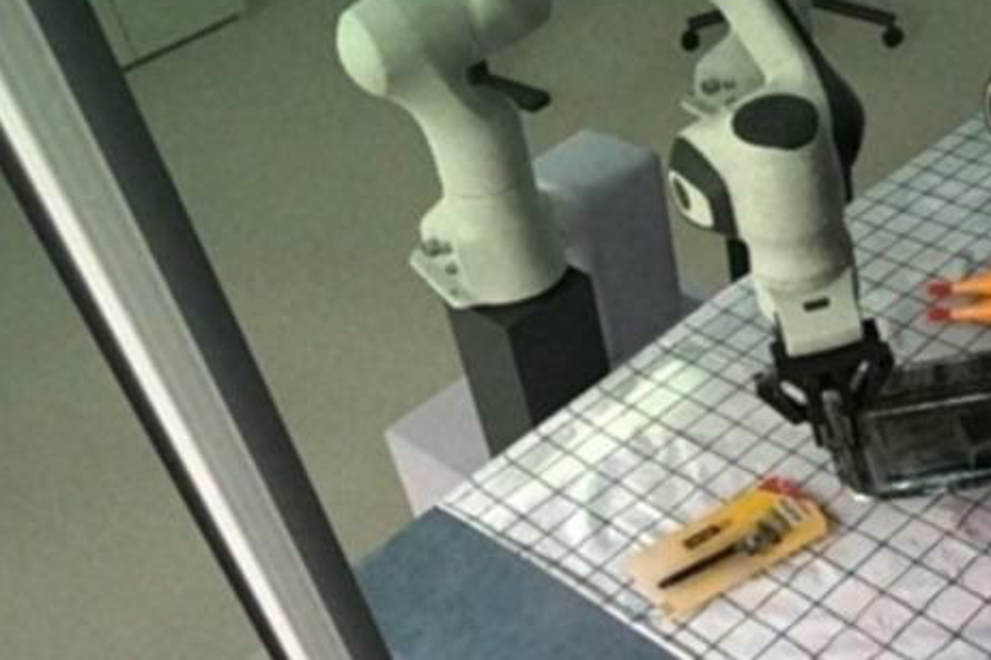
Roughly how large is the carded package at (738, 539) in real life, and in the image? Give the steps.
Real span ≈ 18.3 cm
Endpoints: (645, 591), (808, 501)
Apparent span = sqrt((808 - 645)^2 + (591 - 501)^2) = 186 px
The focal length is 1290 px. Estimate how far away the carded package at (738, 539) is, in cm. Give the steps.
Distance = focal length * real span / apparent span = 1290 * 18.3 / 186 = 126.9 cm
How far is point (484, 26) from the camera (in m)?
1.39
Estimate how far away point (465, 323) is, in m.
1.66
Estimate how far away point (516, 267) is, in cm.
156.5
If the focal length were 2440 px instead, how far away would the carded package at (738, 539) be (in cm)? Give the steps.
Distance = focal length * real span / apparent span = 2440 * 18.3 / 186 = 240.1 cm
